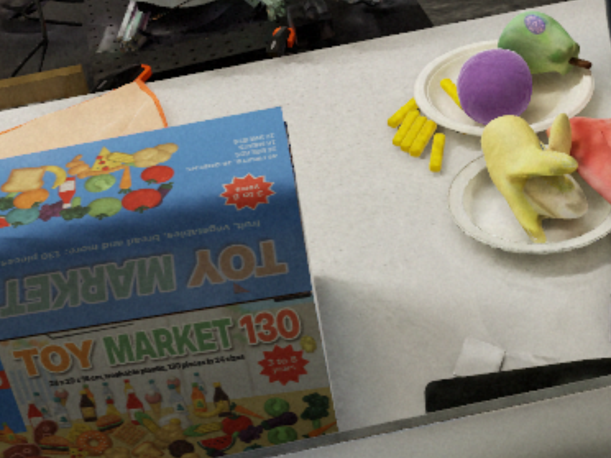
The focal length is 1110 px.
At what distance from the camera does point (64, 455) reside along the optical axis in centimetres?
78.6

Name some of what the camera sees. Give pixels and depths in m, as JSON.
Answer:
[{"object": "yellow plush banana", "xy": [539, 178], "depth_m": 0.965}, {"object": "green toy pear", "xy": [544, 53], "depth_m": 1.110}, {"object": "purple plush fruit", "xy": [509, 92], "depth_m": 1.063}]

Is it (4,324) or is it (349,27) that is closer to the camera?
(4,324)

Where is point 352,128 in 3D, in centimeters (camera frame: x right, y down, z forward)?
(4.8, -10.2, 113.2)

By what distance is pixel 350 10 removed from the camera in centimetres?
160.1

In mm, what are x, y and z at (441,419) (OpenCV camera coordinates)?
(86, 121, 703)

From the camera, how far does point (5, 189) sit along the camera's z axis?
82.0cm

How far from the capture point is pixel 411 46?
1239 millimetres

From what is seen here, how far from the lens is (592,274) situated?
0.93m

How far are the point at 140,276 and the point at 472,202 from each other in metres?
0.38

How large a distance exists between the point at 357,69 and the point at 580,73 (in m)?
0.24

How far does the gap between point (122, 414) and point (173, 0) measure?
896mm

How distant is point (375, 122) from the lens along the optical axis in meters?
1.14

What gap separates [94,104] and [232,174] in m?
0.47

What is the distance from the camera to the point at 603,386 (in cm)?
70.3

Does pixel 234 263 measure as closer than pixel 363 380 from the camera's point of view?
Yes

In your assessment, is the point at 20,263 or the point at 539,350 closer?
the point at 20,263

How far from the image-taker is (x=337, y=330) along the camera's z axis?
914 millimetres
